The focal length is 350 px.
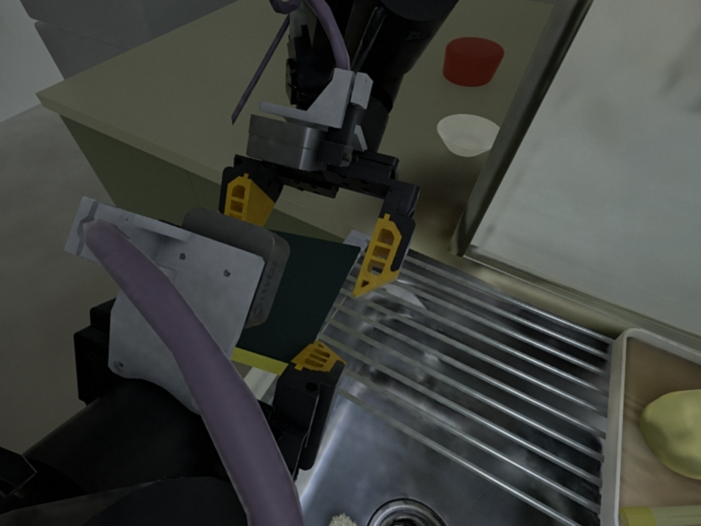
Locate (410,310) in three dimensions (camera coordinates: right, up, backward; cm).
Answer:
(7.0, -5.8, -45.1)

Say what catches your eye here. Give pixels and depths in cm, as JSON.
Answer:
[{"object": "white bowl", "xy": [470, 134], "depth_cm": 59.7}, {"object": "pale yellow tube", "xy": [685, 512], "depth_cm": 27.7}, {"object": "red tapered cylinder", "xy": [472, 69], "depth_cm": 67.8}]

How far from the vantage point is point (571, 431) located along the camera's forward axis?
448 millimetres

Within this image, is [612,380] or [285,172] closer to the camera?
[285,172]

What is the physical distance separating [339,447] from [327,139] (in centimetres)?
42.7

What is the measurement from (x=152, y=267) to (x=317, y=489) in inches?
18.92

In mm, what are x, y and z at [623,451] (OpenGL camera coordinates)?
(214, -149, -306)

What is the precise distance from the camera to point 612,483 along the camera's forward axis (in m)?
0.285

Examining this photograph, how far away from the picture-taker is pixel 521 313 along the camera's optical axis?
40.4cm

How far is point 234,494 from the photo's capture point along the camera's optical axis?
0.212 ft

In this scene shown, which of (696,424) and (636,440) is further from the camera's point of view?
(636,440)

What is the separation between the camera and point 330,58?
413 mm

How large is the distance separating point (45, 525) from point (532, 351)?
41.9 centimetres

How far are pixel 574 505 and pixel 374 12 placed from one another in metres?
0.530

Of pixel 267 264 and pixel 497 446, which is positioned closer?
pixel 267 264

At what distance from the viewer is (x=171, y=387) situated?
135 mm

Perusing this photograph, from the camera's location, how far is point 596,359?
377mm

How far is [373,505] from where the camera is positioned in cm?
44.8
